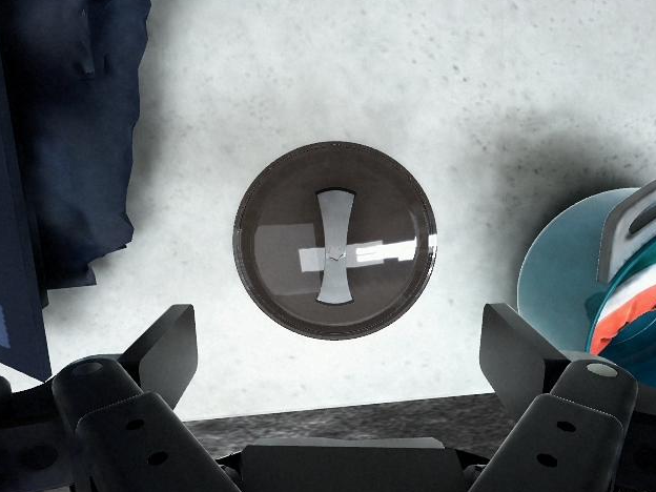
1. Does the spot at pixel (x=214, y=286) appear deeper in the image than the dark blue cloth at pixel (x=55, y=50)? Reply YES or NO.
YES.
2. In terms of depth, which comes first from the camera: the spot at pixel (x=655, y=275) or the spot at pixel (x=509, y=260)?
spot at pixel (x=655, y=275)
3. Am I right that the spot at pixel (x=130, y=182) is closer to the camera than the spot at pixel (x=130, y=89), or not? Reply YES or NO.
NO.
4. Tell me the distance from the viewpoint to the spot at pixel (x=477, y=138). In cm, please.
22.9
5. What's the camera depth reading for the spot at pixel (x=518, y=232) in cm?
24.1
